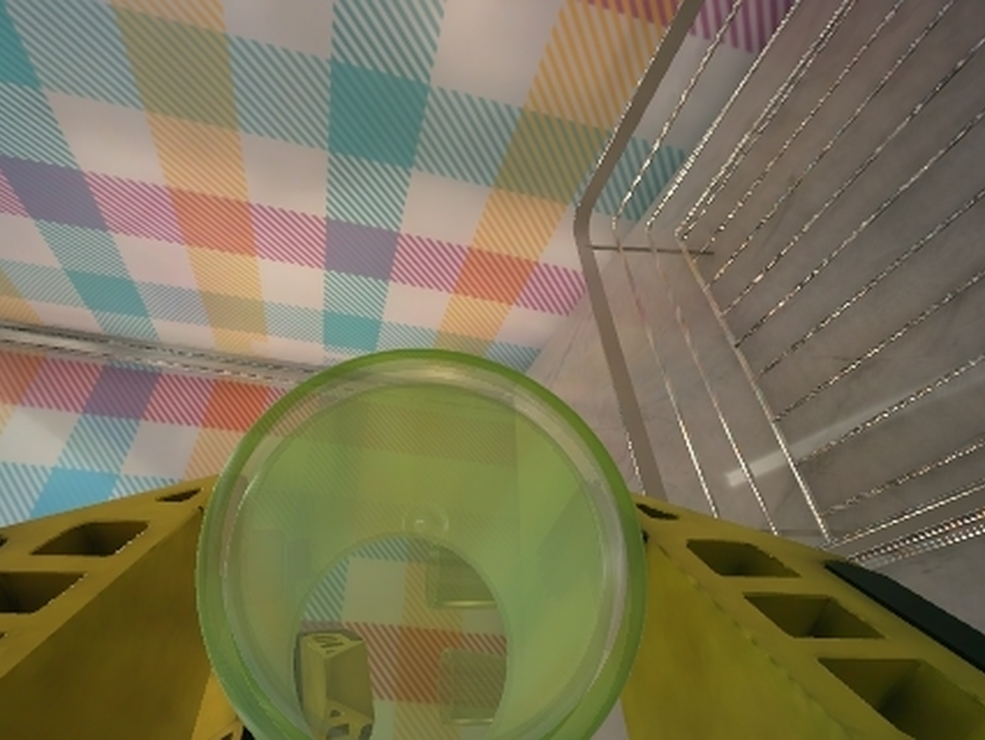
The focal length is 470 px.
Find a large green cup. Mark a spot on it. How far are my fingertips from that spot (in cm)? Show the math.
Where the fingertips would meet: pixel (420, 502), depth ≈ 9.4 cm
Large green cup: pixel (521, 602), depth ≈ 6.0 cm
Ahead = object depth - fingertip depth = 6.0 - 9.4 = -3.4 cm
Right of the fingertips ≈ 1.4 cm
Down from the fingertips ≈ 0.3 cm
Straight-line distance = √(ahead² + right² + down²) = √((-3.4)² + 1.4² + 0.3²) = 3.7 cm
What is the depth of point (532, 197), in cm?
51.6
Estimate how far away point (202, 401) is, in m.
0.782
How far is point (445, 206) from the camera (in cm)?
53.3
